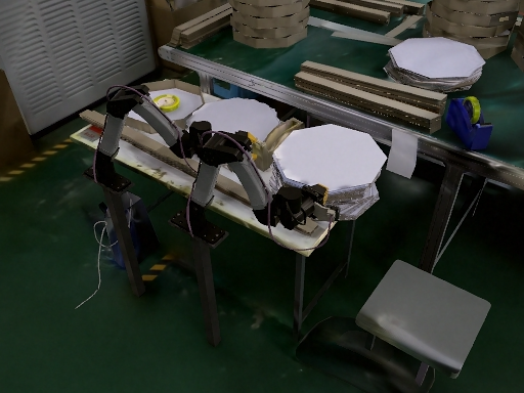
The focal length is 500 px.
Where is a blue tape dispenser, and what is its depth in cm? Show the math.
Location: (463, 120)
Edges: (454, 98), (485, 148)
Apparent size = √((485 - 454)² + (148 - 98)²) = 59 px
Actual size ≈ 21.9 cm
Distance = focal length × actual size / apparent size = 500 × 21.9 / 59 = 185.6 cm
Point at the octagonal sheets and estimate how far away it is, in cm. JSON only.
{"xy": [394, 72], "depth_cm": 209.2}
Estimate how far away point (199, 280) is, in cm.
190.9
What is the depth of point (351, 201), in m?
1.72
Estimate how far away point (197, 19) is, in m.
2.49
